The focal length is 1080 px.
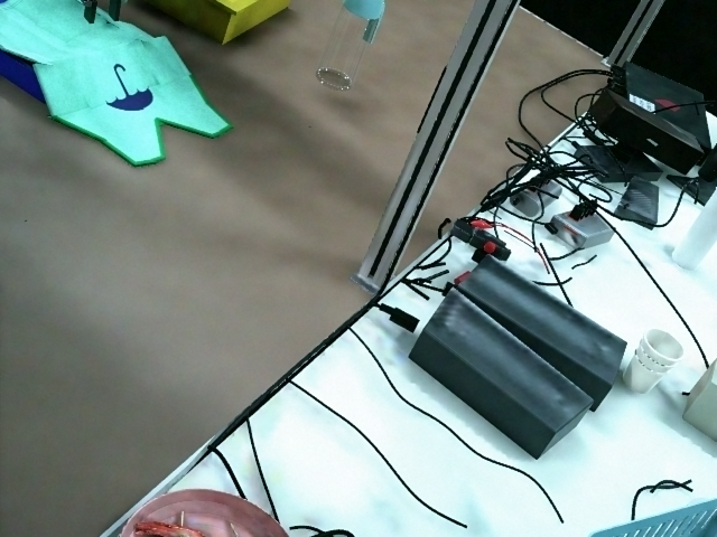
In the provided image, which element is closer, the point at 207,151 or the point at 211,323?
the point at 211,323

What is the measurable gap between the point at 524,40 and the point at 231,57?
31.17 inches

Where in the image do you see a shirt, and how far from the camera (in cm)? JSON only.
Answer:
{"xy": [140, 95], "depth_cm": 168.8}

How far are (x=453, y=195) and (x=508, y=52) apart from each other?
642mm

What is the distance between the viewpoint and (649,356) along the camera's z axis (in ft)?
5.048

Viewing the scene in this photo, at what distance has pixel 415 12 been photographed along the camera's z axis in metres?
2.301

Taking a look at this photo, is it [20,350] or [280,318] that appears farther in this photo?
[280,318]

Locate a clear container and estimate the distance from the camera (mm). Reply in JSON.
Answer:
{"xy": [354, 45], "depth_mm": 1867}

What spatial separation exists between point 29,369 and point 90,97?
1.812ft

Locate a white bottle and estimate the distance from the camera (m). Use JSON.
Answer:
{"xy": [699, 247], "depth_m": 1.866}

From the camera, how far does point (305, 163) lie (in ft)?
5.629

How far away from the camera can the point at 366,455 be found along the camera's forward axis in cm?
129.9

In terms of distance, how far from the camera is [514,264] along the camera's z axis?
172.3cm

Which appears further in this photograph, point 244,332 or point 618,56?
point 618,56

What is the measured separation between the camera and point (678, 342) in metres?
1.566

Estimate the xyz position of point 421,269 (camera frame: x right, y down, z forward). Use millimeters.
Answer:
(95, 1, 1622)

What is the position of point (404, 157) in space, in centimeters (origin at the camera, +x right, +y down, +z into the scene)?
(7.9, -19.0, 183.8)

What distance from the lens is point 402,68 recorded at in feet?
6.838

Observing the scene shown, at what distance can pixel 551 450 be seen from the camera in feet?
4.666

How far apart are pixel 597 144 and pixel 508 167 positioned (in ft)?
0.880
